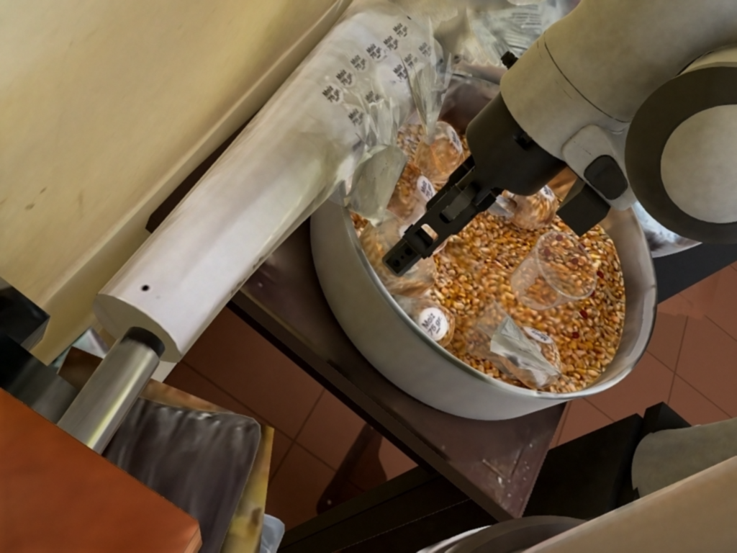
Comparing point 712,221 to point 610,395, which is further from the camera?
point 610,395

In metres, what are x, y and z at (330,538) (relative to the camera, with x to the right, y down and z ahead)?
(-0.051, 0.350, 1.052)

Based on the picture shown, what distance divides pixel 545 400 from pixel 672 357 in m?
1.567

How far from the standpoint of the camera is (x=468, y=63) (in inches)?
33.15

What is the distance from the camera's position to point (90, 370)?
0.409 m

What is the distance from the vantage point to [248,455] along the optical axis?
413 mm

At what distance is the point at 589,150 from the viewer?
538mm

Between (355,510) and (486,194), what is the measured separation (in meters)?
0.540

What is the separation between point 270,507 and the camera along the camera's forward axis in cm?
143.2

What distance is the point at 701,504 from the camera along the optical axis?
177 mm

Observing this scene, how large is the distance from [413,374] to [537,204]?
0.874ft

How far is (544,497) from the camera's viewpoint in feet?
3.108

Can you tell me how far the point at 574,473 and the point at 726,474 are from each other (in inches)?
30.85

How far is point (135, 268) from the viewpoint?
0.561 metres

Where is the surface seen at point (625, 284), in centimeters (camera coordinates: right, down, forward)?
(28.7, 0.9, 87.7)

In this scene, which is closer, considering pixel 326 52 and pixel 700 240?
pixel 700 240

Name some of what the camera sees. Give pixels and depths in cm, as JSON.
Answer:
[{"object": "round metal bowl", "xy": [473, 389], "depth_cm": 70.6}, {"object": "filled kernel bag", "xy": [519, 352], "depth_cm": 68.3}, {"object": "clear plastic cup", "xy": [571, 270], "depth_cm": 83.6}]
